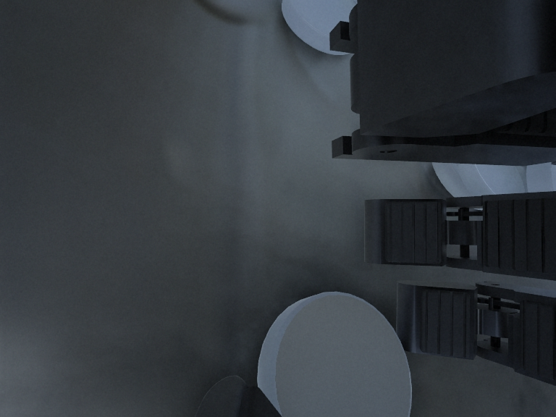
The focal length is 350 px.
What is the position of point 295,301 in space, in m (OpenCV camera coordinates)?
(0.006, 0.035, 0.132)

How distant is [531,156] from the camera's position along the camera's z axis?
0.228ft

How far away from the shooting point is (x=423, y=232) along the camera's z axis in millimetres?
116

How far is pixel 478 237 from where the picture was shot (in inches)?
4.52

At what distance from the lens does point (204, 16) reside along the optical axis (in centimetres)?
17.5

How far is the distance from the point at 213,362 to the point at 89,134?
9.2 cm

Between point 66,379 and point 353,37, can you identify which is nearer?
point 353,37

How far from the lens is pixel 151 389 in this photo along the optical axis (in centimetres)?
10.4

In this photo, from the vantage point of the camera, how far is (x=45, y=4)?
14.4 centimetres

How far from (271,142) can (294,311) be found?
0.263ft

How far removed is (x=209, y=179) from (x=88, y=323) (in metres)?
0.07

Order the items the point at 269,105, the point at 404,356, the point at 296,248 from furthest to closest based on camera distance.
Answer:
the point at 269,105 > the point at 296,248 > the point at 404,356

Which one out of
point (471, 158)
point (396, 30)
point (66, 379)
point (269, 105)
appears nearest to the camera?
point (396, 30)

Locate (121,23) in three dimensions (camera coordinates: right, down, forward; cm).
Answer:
(-6.9, -8.2, 15.4)

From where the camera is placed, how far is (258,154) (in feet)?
0.50

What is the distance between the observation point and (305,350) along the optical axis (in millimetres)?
105

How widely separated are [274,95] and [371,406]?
0.14 metres

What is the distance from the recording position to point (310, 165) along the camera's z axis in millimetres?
162

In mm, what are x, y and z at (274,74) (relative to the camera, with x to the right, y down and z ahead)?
(-2, -68, 177)

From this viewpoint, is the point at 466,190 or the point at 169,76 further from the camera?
the point at 466,190

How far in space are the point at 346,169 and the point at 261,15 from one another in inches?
3.94

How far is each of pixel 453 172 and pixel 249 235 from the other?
0.387 ft

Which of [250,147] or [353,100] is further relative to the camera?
[250,147]
